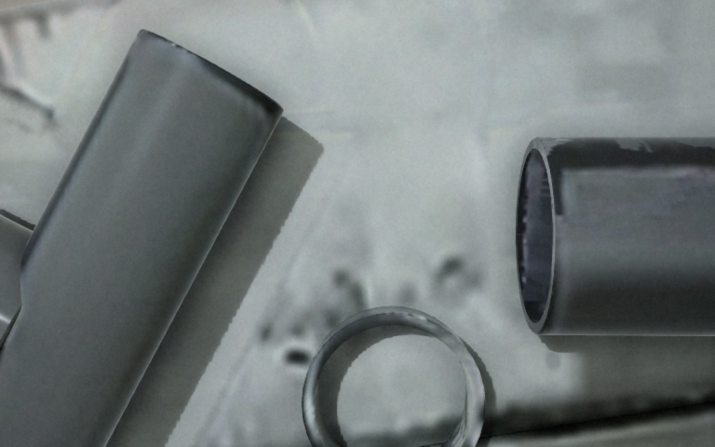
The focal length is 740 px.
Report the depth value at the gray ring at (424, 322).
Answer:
11.7 cm
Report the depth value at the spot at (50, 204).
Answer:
10.7 cm
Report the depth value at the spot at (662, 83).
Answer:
12.5 cm
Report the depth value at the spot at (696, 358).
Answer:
12.5 cm
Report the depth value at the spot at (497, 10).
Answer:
12.5 cm
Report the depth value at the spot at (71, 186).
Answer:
10.4 cm
